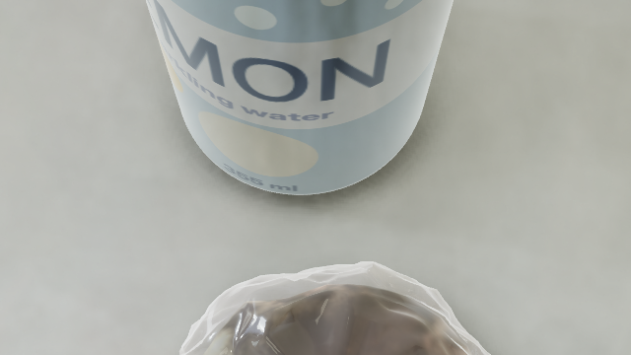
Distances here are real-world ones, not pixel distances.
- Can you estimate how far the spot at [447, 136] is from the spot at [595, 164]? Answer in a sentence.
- The straight-line distance between the spot at [595, 164] and the spot at [447, 136] is 4.0 centimetres.
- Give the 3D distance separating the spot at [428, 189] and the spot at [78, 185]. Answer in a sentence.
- A straight line from the spot at [428, 189] to the spot at [78, 185] would be 9.3 centimetres long.
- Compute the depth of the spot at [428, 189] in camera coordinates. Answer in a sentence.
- Along the camera's viewing axis, the spot at [428, 189] is 23.6 centimetres out.
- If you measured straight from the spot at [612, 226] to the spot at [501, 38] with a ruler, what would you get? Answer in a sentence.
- The distance of the spot at [612, 226] from the spot at [501, 38] is about 6.0 centimetres.
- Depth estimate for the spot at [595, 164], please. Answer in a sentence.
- From where the picture was taken, the spot at [595, 164] is about 23.9 centimetres away.
